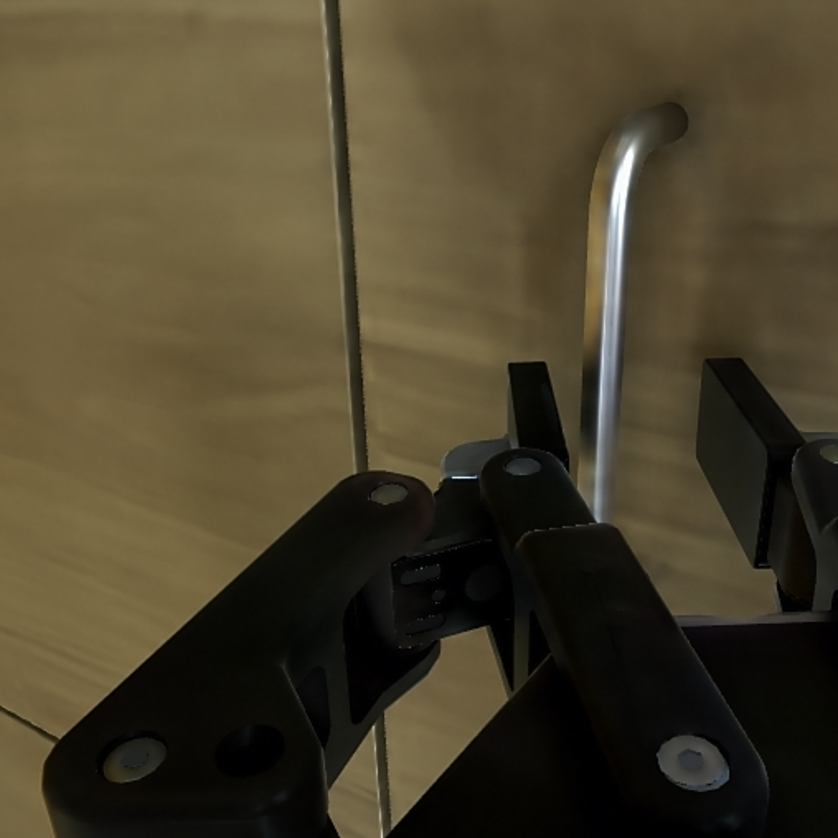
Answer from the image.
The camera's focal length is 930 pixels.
Where is the surface at (144, 137) vertically relative to where my hand is pointing, in the wrist camera image?
=> up by 3.5 centimeters
How far should I advance the hand so its fingertips are level with the surface at (144, 137)?
=> about 9.5 centimeters
How far in front of the tool tip does the surface at (470, 306) sit along the approach axis, ignoring sideways offset?
=> about 4.2 centimeters
right of the claw: the surface at (144, 137)? Answer yes or no.
=> no
Does the end effector need a leftward or rightward shift to align with the surface at (470, 306)?
=> left
